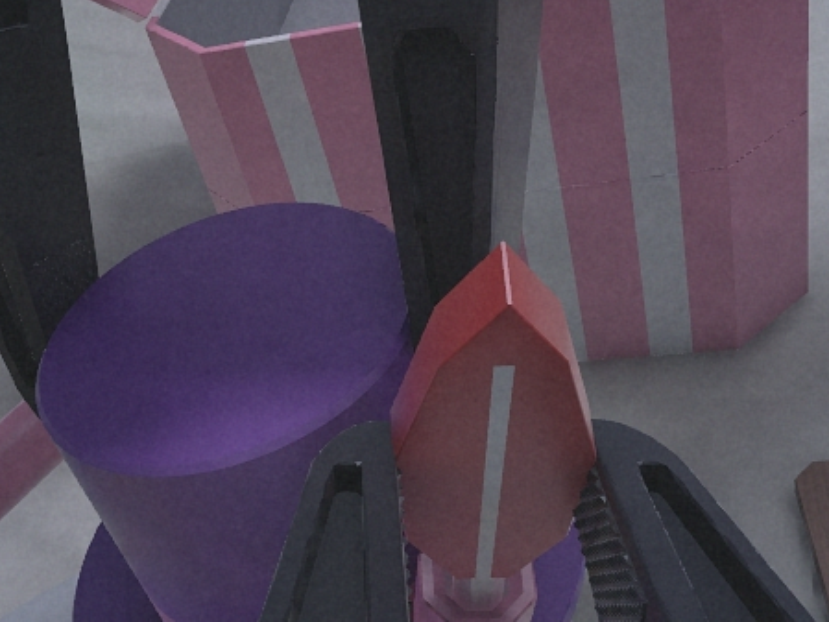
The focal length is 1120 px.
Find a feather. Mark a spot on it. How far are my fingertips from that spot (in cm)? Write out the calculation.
Where the fingertips would meet: pixel (484, 465), depth ≈ 10.6 cm
Feather: pixel (527, 438), depth ≈ 9.5 cm
Forward = object depth − fingertip depth = 9.5 − 10.6 = -1.1 cm
Right of the fingertips ≈ 0.2 cm
Down from the fingertips ≈ -0.4 cm
Total distance = √(forward² + right² + down²) = √((-1.1)² + 0.2² + (-0.4)²) = 1.2 cm
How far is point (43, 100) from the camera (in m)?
0.143
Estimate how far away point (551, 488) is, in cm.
10.2
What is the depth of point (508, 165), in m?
0.119
